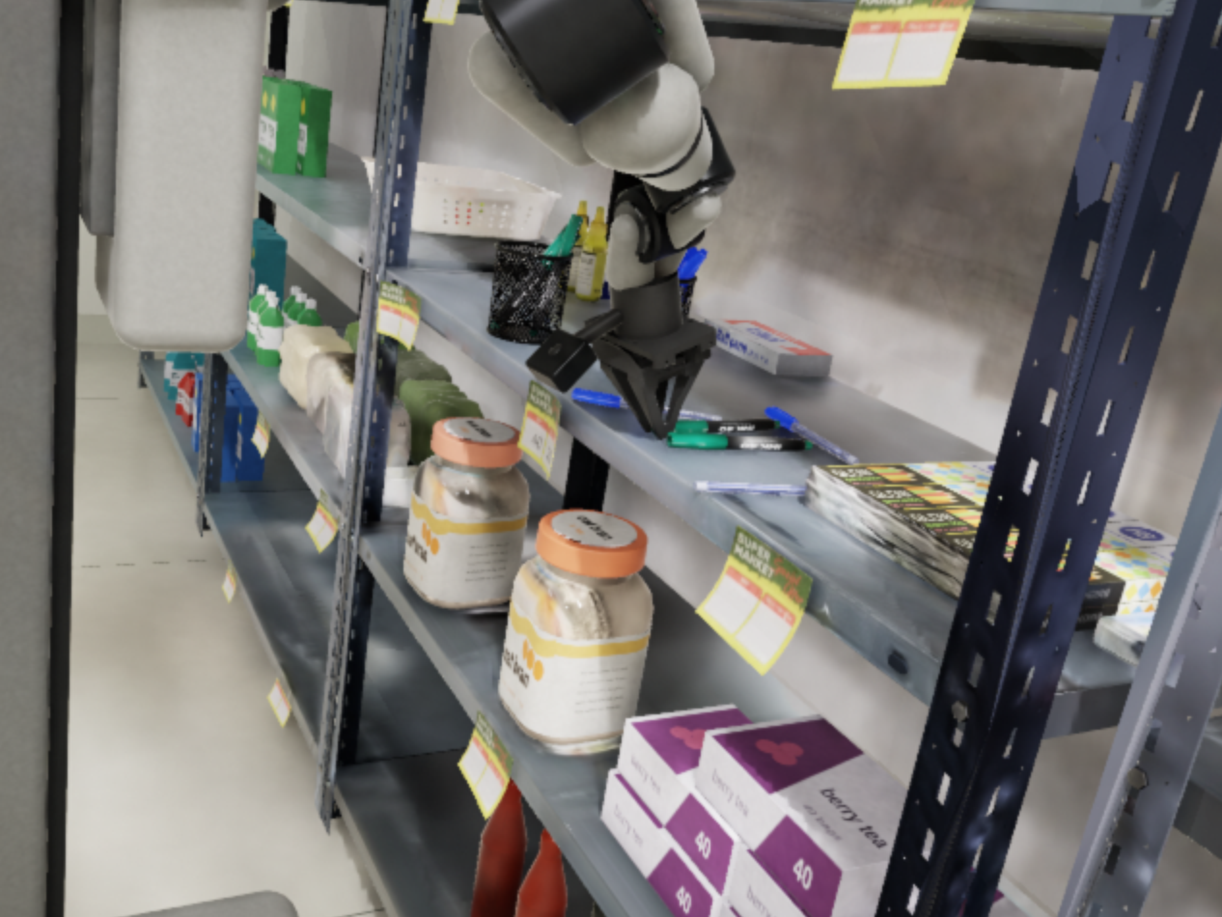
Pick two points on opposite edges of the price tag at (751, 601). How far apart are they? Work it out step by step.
True span ≈ 7.3 cm
Edge pixels: (726, 640), (782, 556)
Span in pixels = √((782 − 726)² + (640 − 556)²) = 101 px
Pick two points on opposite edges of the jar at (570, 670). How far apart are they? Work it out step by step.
True span ≈ 18.0 cm
Edge pixels: (557, 745), (587, 577)
Span in pixels = √((587 − 557)² + (745 − 577)²) = 171 px
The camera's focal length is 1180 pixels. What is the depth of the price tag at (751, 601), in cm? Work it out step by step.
Distance from the camera = focal length × true span ÷ span in pixels = 1180 × 7.3 ÷ 101 = 85.3 cm
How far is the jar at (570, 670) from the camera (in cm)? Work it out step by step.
Distance from the camera = focal length × true span ÷ span in pixels = 1180 × 18.0 ÷ 171 = 124.2 cm
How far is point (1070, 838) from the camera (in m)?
1.151
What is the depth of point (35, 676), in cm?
91.9
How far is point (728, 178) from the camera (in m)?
0.846
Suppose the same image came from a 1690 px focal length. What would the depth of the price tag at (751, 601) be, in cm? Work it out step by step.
Distance from the camera = focal length × true span ÷ span in pixels = 1690 × 7.3 ÷ 101 = 122.1 cm
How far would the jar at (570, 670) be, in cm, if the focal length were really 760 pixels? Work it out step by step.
Distance from the camera = focal length × true span ÷ span in pixels = 760 × 18.0 ÷ 171 = 80.0 cm
